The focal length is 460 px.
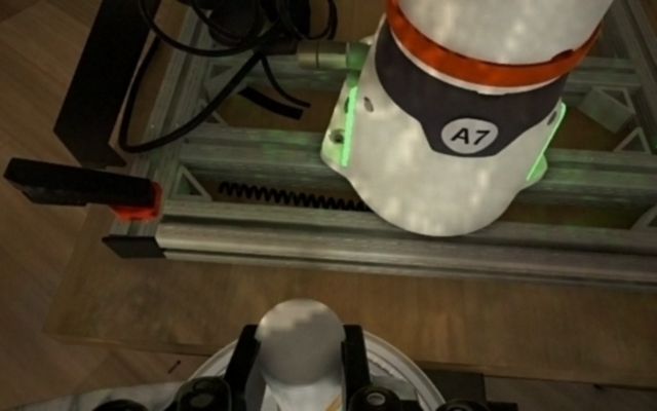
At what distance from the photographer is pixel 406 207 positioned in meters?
0.337

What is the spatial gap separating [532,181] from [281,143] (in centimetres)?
21.1

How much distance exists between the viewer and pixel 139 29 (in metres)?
0.520

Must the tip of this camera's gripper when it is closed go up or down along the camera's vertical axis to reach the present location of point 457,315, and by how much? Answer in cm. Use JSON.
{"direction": "down", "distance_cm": 3.8}

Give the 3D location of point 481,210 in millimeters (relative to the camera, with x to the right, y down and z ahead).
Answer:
(114, 3, 337)

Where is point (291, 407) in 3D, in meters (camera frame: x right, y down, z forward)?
(-0.013, 0.068, 0.153)

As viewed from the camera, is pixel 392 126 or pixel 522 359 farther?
pixel 522 359

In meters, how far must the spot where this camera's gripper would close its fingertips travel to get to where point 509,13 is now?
0.165

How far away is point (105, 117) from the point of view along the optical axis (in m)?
0.451

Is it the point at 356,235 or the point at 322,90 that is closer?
the point at 356,235

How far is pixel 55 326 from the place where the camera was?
1.136 feet

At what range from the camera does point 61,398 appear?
29.7 centimetres

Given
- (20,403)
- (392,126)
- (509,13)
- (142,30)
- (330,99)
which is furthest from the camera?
(20,403)

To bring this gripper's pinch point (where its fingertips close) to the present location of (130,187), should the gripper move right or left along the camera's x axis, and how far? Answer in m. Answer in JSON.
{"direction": "left", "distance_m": 0.134}

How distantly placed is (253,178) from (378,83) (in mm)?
158

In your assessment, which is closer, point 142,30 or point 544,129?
point 544,129

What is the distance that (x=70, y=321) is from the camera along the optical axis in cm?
34.8

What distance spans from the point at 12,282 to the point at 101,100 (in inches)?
35.41

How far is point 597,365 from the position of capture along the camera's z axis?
34.1 centimetres

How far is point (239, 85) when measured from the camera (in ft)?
1.530

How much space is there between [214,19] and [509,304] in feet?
1.156

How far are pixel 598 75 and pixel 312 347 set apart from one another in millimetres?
446

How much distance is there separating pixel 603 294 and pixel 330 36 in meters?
0.333

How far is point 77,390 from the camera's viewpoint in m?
0.991

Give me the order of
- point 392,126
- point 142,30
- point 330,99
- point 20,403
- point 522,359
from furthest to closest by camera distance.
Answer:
1. point 20,403
2. point 142,30
3. point 330,99
4. point 522,359
5. point 392,126

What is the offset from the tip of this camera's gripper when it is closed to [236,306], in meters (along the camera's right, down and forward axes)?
(-0.063, 0.030, 0.204)

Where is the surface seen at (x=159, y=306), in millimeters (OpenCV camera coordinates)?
(-132, 79, 356)
